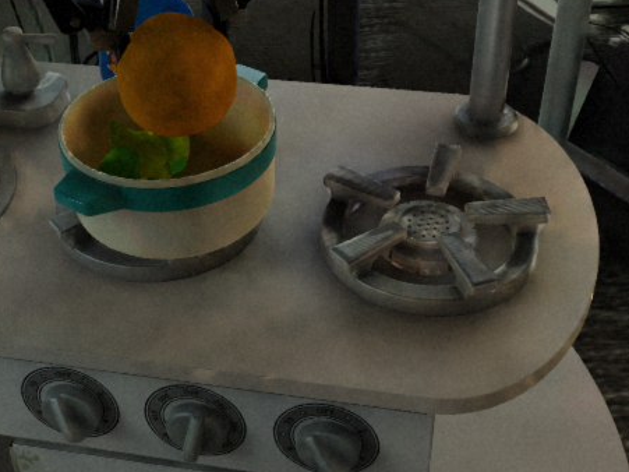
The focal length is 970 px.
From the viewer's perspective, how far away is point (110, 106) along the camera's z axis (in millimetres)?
592

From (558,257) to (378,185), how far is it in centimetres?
11.5

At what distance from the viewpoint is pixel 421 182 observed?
63.4 centimetres

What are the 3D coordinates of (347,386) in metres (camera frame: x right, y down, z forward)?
(0.017, 0.077, 0.509)

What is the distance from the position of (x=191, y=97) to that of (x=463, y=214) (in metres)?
0.21

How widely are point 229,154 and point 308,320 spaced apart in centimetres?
13.4

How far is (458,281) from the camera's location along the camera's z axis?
1.796 feet

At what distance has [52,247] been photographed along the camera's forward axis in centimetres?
59.5

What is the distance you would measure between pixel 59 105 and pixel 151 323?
238 mm

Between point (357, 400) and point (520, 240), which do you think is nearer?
point (357, 400)

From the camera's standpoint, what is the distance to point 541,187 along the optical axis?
0.64m

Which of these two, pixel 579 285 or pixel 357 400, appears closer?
pixel 357 400

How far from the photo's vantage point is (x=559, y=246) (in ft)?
1.95

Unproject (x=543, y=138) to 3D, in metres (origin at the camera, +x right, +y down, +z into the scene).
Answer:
(0.161, -0.068, 0.685)

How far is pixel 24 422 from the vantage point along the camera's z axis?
1.915 feet

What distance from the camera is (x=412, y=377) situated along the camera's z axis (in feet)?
1.69

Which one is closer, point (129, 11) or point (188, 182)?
point (129, 11)
